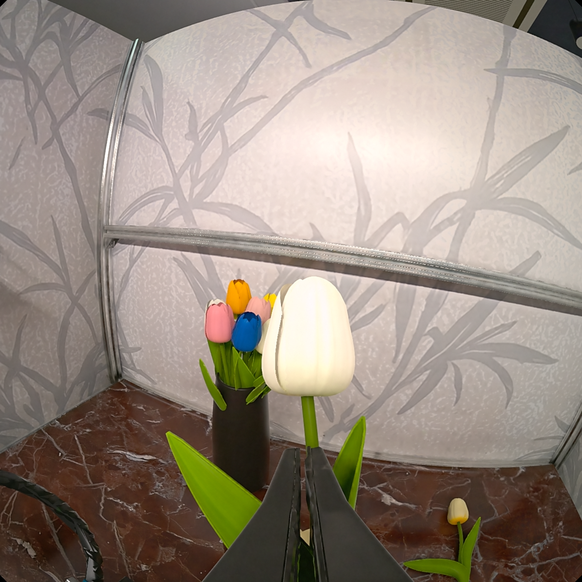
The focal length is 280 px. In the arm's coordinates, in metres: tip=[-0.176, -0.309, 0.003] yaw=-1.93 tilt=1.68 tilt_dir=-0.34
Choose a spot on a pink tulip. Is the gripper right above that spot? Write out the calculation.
Pink tulip: at (217, 313)
Where the gripper would land: (285, 545)
Error right in the picture ~ -0.086 m
Error up in the picture ~ 0.207 m
Picture right, in the arm's axes = (cos(yaw), sin(yaw)) = (cos(-1.93), sin(-1.93)) = (-0.352, -0.936)
Picture up, in the arm's axes = (-sin(yaw), cos(yaw)) = (0.936, -0.352)
Move = error right * picture right + error up * picture up = -0.086 * (-0.352, -0.936) + 0.207 * (0.936, -0.352) = (0.224, 0.008) m
New position = tip + move = (-0.176, -0.309) + (0.224, 0.008) = (0.048, -0.301) m
Distance to move = sqrt(0.224**2 + 0.008**2) = 0.224 m
Lined up (within 0.02 m)? 0.224 >= 0.02, so no
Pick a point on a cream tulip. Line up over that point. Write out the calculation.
Cream tulip: at (458, 516)
Where the gripper would land: (285, 545)
Error right in the picture ~ 0.286 m
Error up in the picture ~ 0.124 m
Picture right, in the arm's axes = (cos(yaw), sin(yaw)) = (cos(-1.93), sin(-1.93)) = (-0.352, -0.936)
Picture up, in the arm's axes = (-sin(yaw), cos(yaw)) = (0.936, -0.352)
Move = error right * picture right + error up * picture up = 0.286 * (-0.352, -0.936) + 0.124 * (0.936, -0.352) = (0.015, -0.311) m
New position = tip + move = (-0.176, -0.309) + (0.015, -0.311) = (-0.161, -0.620) m
Distance to move = sqrt(0.015**2 + (-0.311)**2) = 0.311 m
Lined up to begin with (within 0.02 m)? 0.311 >= 0.02, so no
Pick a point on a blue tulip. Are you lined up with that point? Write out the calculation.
Blue tulip: at (243, 334)
Where the gripper would land: (285, 545)
Error right in the picture ~ -0.054 m
Error up in the picture ~ 0.197 m
Picture right, in the arm's axes = (cos(yaw), sin(yaw)) = (cos(-1.93), sin(-1.93)) = (-0.352, -0.936)
Picture up, in the arm's axes = (-sin(yaw), cos(yaw)) = (0.936, -0.352)
Move = error right * picture right + error up * picture up = -0.054 * (-0.352, -0.936) + 0.197 * (0.936, -0.352) = (0.203, -0.019) m
New position = tip + move = (-0.176, -0.309) + (0.203, -0.019) = (0.027, -0.328) m
Distance to move = sqrt(0.203**2 + (-0.019)**2) = 0.204 m
Lined up (within 0.02 m)? 0.204 >= 0.02, so no
